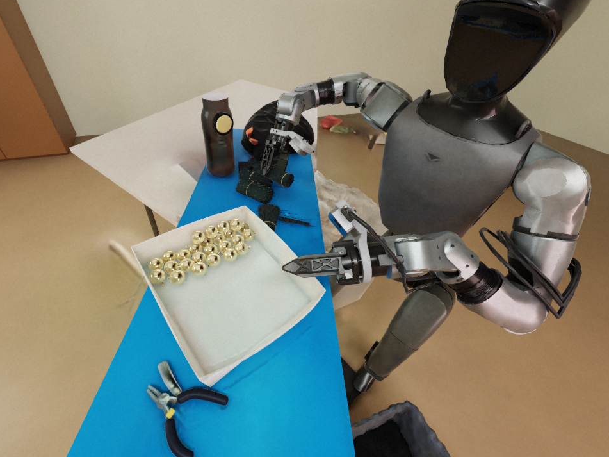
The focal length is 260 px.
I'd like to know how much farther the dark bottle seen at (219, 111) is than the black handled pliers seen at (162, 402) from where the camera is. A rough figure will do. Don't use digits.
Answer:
thirty-six centimetres
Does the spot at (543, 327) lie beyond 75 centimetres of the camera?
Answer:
yes
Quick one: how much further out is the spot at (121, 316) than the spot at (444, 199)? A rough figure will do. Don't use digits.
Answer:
seventy-one centimetres
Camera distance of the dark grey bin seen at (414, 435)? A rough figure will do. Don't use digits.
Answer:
eighty-five centimetres
